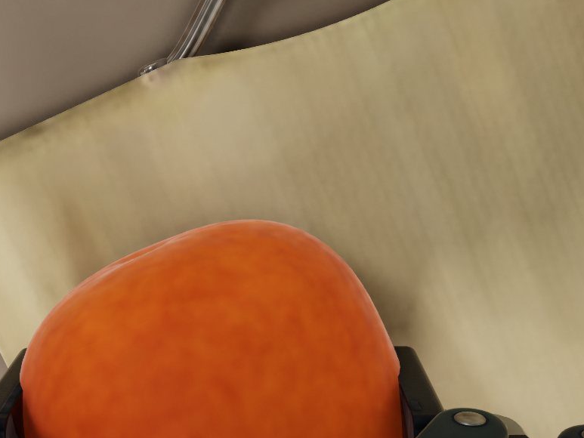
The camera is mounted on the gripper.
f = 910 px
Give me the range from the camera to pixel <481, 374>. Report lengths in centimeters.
21.1 cm or so.

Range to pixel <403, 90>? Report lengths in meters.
Looks like 0.200 m.

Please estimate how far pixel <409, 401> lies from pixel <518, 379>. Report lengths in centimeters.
It comes to 6.2 cm.

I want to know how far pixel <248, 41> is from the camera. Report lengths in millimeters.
That's 218 mm.

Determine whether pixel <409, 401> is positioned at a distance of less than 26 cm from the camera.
Yep.

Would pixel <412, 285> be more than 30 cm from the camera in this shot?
Nope.

